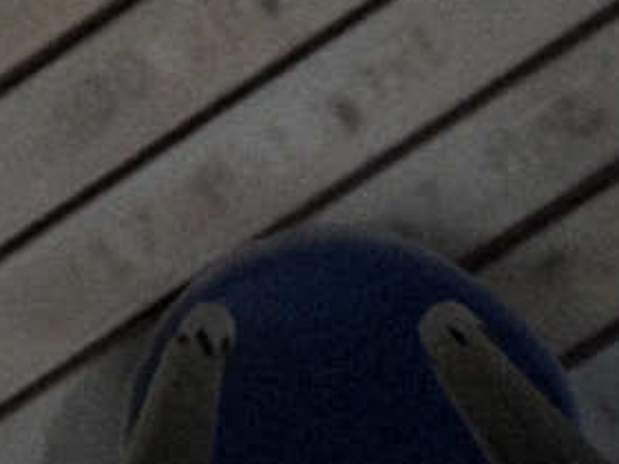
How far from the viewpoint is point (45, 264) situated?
189mm

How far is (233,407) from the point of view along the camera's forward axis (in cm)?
15.9

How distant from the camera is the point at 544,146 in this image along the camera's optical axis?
189mm

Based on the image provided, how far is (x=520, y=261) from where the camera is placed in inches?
7.51

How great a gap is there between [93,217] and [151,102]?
20 millimetres

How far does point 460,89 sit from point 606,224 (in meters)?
0.032

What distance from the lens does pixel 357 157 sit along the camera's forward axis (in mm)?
189

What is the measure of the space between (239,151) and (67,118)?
28 mm

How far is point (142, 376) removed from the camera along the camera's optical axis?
16.1 centimetres

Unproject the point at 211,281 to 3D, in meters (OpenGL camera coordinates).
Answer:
(-0.014, -0.007, -0.162)

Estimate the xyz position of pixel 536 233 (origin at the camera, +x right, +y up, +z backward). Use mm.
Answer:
(36, 0, -190)

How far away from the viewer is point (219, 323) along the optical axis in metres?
0.054

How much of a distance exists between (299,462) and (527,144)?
0.212 ft

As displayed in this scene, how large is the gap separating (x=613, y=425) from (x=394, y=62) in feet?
0.225

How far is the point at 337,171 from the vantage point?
0.619 ft

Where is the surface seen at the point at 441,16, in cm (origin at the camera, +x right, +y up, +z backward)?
(2.0, 3.4, -18.7)

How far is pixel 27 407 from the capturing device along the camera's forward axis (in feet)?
0.625
